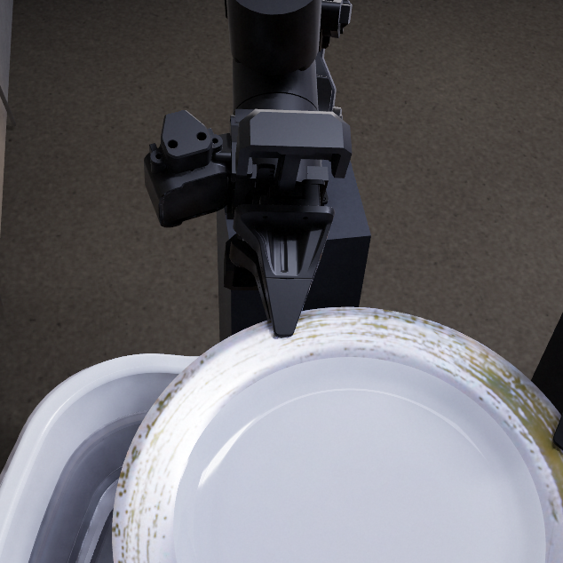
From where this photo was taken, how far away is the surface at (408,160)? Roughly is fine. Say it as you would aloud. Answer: Two hundred twenty-three centimetres.
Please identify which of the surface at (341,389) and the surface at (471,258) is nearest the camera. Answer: The surface at (341,389).
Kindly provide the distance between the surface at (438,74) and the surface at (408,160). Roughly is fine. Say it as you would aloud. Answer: Thirty-three centimetres.
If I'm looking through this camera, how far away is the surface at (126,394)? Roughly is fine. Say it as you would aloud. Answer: Sixty centimetres.
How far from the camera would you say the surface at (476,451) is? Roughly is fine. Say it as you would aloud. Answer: Fifty-three centimetres.
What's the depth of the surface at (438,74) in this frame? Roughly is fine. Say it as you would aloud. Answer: Two hundred forty-two centimetres.
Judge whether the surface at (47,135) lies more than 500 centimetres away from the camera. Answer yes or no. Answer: No.
